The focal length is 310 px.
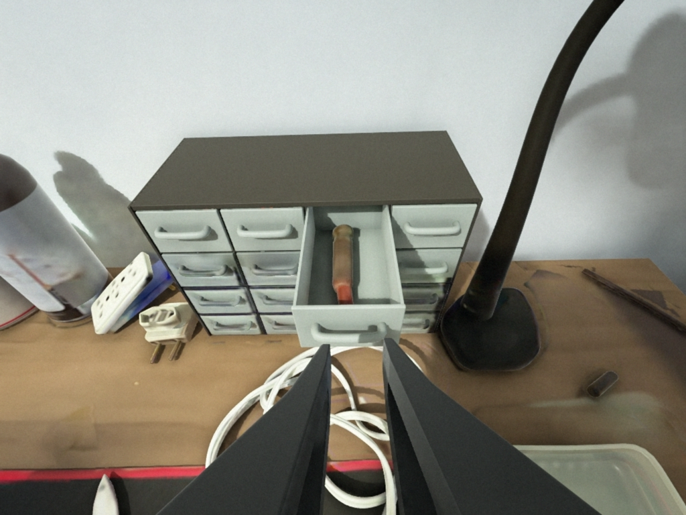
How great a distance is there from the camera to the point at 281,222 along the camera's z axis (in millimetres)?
201

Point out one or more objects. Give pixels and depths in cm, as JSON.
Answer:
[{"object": "coiled white cable", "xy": [389, 496], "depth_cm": 19.0}, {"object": "parts cabinet", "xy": [419, 259], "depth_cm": 22.4}, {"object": "white plug adapter", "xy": [170, 328], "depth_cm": 28.2}, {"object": "black desk lamp", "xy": [510, 330], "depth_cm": 28.0}, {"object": "white multi-socket outlet", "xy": [106, 314], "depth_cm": 29.7}]

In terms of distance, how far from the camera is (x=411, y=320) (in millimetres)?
282

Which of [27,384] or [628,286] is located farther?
[628,286]

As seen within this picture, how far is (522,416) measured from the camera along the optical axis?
24.6cm

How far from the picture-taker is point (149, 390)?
10.57 inches

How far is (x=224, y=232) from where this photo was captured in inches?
8.15

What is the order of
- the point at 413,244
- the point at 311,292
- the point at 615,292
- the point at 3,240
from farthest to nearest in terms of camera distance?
the point at 615,292
the point at 3,240
the point at 413,244
the point at 311,292

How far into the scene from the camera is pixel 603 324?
11.84 inches

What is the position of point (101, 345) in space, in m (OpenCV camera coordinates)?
(-0.235, 0.086, 0.300)

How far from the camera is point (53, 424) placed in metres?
0.25

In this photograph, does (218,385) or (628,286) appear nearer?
(218,385)

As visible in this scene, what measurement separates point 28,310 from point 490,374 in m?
0.46

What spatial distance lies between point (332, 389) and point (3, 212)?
0.29m

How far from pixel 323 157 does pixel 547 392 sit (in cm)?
26.5

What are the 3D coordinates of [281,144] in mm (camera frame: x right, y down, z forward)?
(-50, -90, 247)

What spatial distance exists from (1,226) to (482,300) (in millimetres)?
394

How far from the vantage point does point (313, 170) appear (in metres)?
0.22
